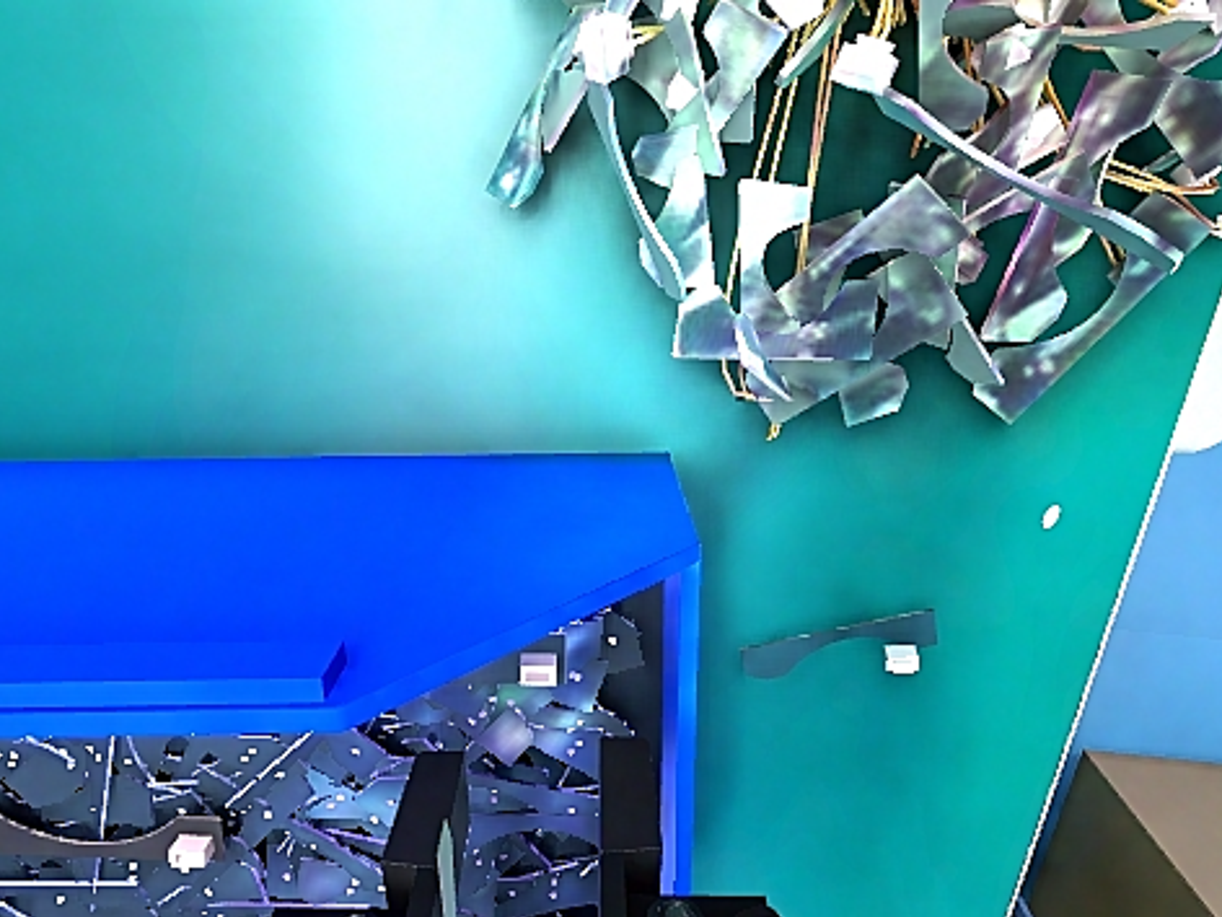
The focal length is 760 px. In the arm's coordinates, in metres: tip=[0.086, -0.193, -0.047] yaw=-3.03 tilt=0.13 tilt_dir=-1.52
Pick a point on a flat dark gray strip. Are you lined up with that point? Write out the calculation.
Flat dark gray strip: pixel (925, 628)
Where the gripper would land: (543, 675)
Error right in the picture: about 0.089 m
Error up in the picture: about -0.012 m (measured parallel to the ground, though from here the point appears above the landing spot)
Picture right, in the arm's axes = (cos(yaw), sin(yaw)) = (cos(-3.03), sin(-3.03)) = (-0.994, -0.111)
Picture up, in the arm's axes = (-sin(yaw), cos(yaw)) = (0.111, -0.994)
Move = error right * picture right + error up * picture up = 0.089 * (-0.994, -0.111) + (-0.012) * (0.111, -0.994) = (-0.090, 0.002) m
New position = tip + move = (0.086, -0.193) + (-0.090, 0.002) = (-0.004, -0.191) m
Distance to move = sqrt((-0.090)^2 + 0.002^2) = 0.090 m
Lined up (within 0.02 m)? 0.090 >= 0.02, so no
